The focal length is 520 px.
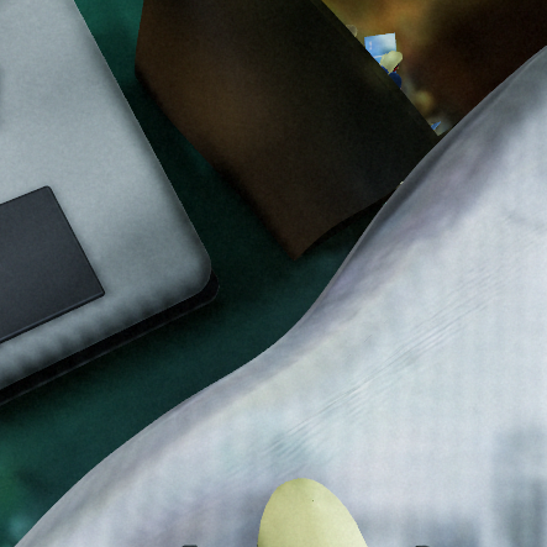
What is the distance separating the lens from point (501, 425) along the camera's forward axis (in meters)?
0.139

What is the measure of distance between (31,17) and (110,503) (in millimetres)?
730

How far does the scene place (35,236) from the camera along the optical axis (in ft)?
2.052

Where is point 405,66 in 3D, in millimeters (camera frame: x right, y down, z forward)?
(222, -344, 902)

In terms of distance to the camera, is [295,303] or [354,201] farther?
[295,303]

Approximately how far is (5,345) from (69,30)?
40.5cm

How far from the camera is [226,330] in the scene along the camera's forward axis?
32.81 inches

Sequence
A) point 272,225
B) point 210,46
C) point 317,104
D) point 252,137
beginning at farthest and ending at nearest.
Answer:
point 272,225, point 252,137, point 210,46, point 317,104

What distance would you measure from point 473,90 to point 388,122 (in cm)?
42.8

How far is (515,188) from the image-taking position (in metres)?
0.157

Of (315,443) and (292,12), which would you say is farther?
(292,12)

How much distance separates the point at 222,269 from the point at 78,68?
1.121 feet

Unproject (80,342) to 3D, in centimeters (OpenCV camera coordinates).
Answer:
(-23.3, 8.5, 63.5)

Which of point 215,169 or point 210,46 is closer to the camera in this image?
point 210,46

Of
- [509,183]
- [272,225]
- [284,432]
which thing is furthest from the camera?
[272,225]

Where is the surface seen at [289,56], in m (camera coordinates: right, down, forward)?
(0.016, -0.203, 0.513)

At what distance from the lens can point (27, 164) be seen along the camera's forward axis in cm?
65.1

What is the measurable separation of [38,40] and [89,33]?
0.217 ft

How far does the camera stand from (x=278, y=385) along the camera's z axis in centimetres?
14.3

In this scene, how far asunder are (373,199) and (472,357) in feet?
1.399

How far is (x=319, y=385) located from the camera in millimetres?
136

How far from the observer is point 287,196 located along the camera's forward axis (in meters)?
0.740

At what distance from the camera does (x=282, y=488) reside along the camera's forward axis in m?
0.109
